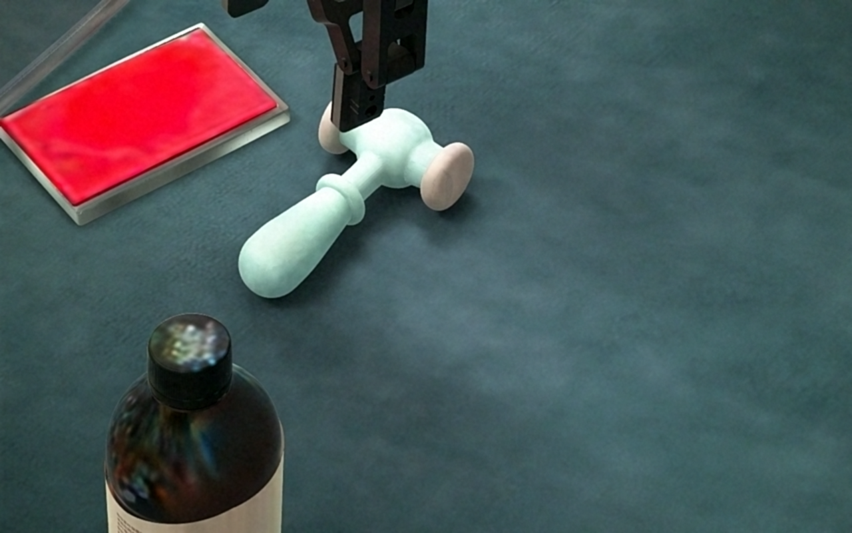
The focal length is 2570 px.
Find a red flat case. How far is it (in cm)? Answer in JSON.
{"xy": [126, 158], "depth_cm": 122.9}
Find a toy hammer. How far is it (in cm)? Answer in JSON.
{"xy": [289, 237], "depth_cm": 116.7}
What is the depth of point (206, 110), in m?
1.252
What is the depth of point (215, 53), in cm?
127.9
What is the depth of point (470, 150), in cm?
121.4
